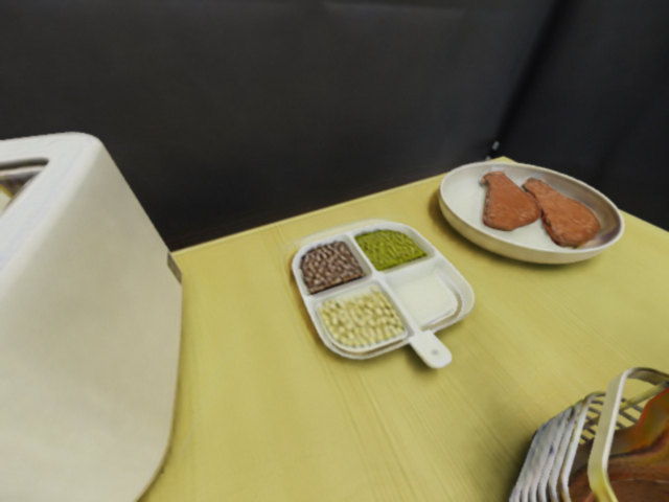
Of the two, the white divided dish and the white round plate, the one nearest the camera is the white divided dish.
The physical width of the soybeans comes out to 7 cm.
